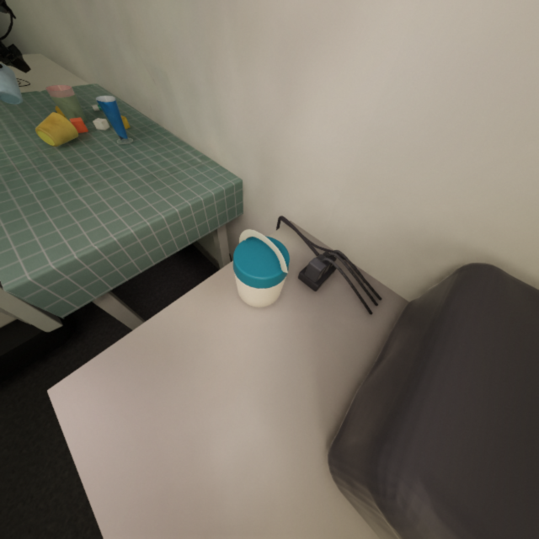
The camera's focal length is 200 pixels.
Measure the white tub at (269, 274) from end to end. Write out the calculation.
Real size ~ 14.0 cm
Edges: (245, 302), (270, 237)
Size in pixels = sqrt((270 - 245)**2 + (302 - 237)**2) = 70 px
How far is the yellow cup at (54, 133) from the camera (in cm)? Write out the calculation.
Real size ~ 10.2 cm
Edges: (46, 142), (68, 120)
Size in pixels = sqrt((68 - 46)**2 + (142 - 120)**2) = 31 px
Depth = focal length * real size / size in pixels = 200 * 10.2 / 31 = 65.8 cm
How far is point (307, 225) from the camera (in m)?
0.548
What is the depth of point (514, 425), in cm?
16.8
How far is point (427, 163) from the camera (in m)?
0.300
